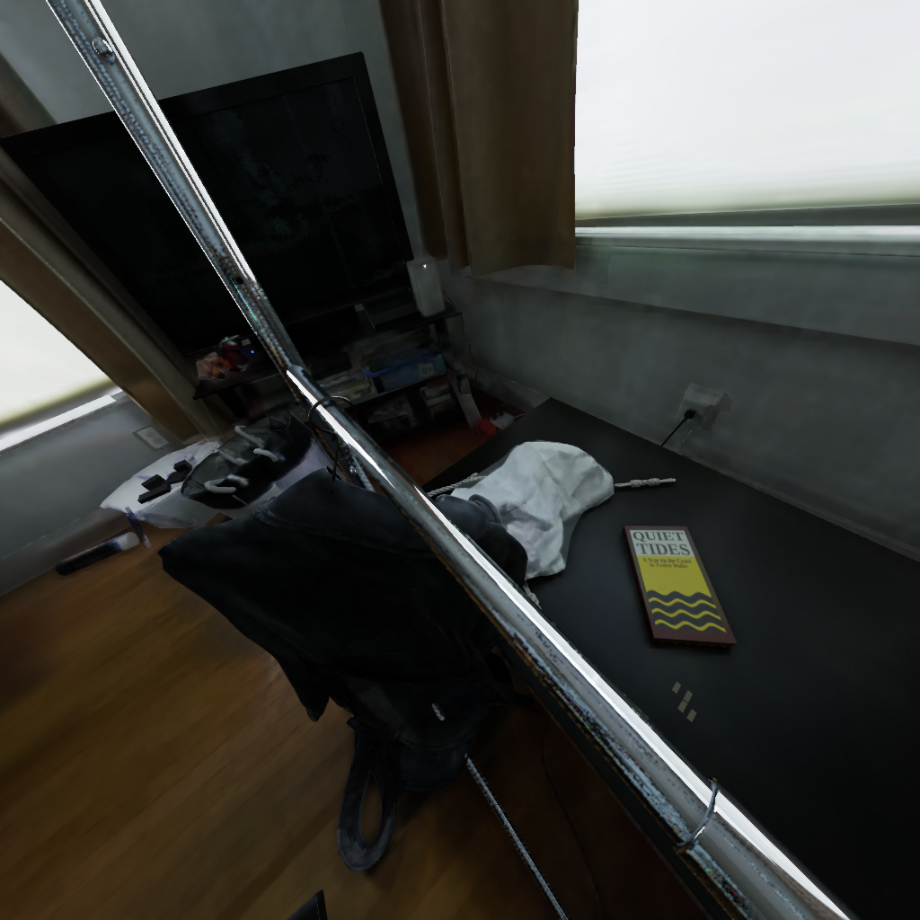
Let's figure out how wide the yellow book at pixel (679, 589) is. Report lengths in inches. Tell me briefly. Maybe 4.4 in.
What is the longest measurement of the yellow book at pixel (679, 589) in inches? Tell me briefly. It's 7.3 in long.
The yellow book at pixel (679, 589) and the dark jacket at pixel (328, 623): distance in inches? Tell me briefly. Roughly 21.2 in in a straight line.
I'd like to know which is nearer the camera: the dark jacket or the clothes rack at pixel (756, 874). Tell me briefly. I'd say the clothes rack.
